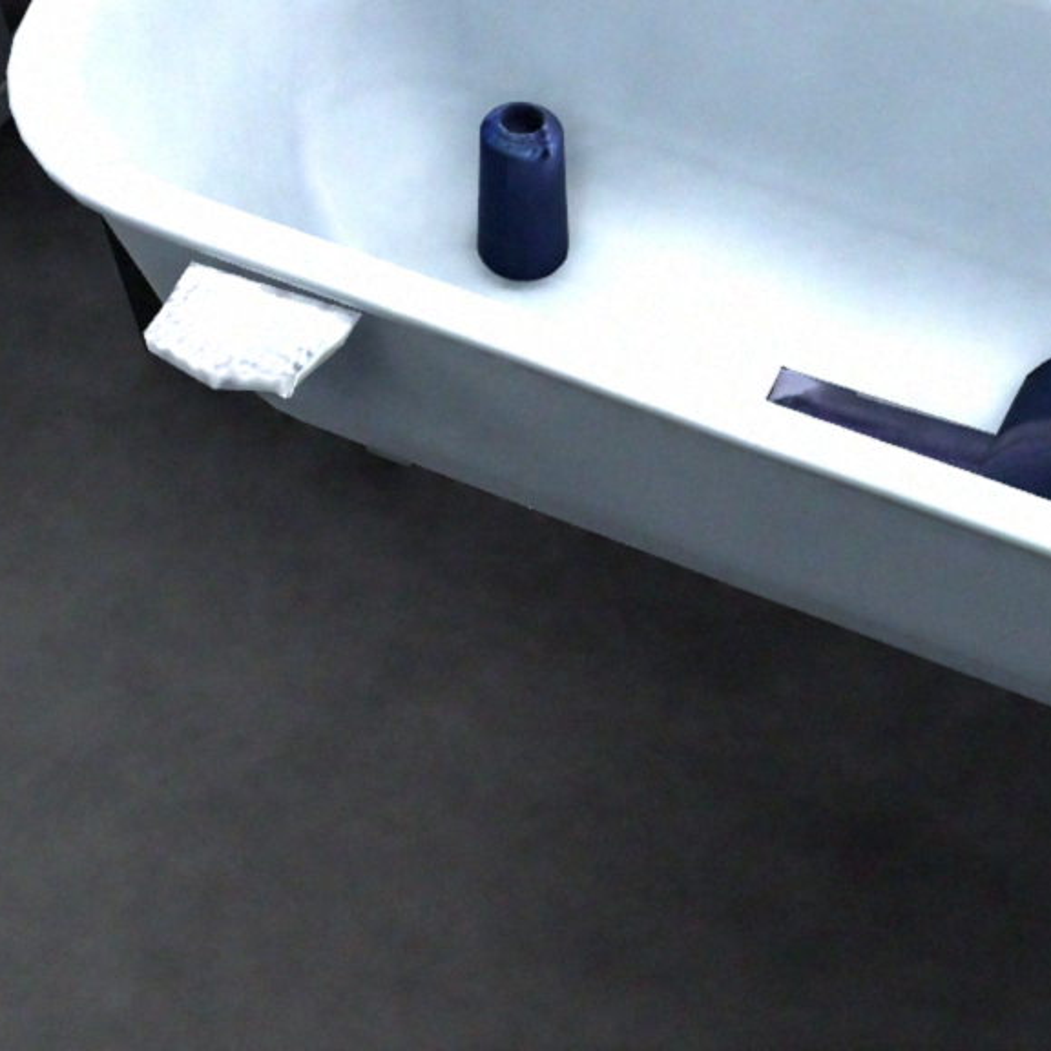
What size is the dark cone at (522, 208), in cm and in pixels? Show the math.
Physical size ≈ 10.5 cm
Edges: (522, 102), (522, 280)
Size in the image = 280 - 102 = 178 px
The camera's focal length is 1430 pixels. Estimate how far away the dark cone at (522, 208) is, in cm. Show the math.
Distance = focal length × physical size / size in the image = 1430 × 10.5 / 178 = 84.4 cm
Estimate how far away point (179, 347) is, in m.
0.570
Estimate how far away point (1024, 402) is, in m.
0.791
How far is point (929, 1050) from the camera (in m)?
1.066
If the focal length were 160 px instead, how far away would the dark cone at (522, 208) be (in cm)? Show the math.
Distance = focal length × physical size / size in the image = 160 × 10.5 / 178 = 9.4 cm
